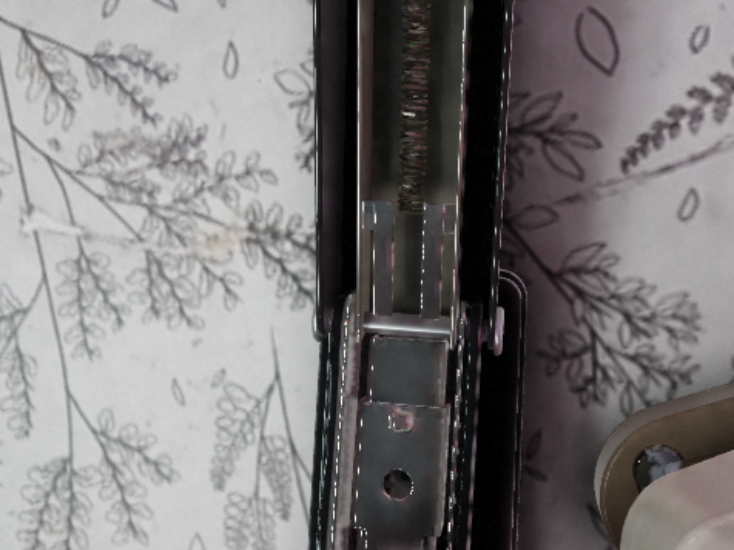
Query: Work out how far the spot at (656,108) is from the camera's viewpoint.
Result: Looks like 4.9 in.
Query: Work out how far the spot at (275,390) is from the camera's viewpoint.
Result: Looks like 5.5 in.
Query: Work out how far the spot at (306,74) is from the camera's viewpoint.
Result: Looks like 5.3 in.
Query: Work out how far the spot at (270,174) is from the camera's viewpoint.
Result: Looks like 5.4 in.
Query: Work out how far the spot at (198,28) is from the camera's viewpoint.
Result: Looks like 5.4 in.
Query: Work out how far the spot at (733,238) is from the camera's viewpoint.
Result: Looks like 4.9 in.
